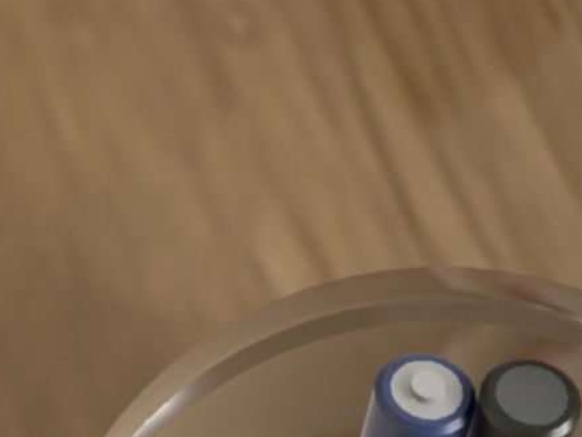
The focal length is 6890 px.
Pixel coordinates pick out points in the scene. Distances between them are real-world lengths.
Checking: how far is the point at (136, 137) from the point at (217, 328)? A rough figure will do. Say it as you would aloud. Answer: Two centimetres.
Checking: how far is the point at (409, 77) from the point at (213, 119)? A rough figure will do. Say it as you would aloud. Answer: Two centimetres.
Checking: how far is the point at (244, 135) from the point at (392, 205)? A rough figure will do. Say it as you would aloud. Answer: Two centimetres.
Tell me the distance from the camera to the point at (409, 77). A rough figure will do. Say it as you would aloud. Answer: Seventy-four centimetres.
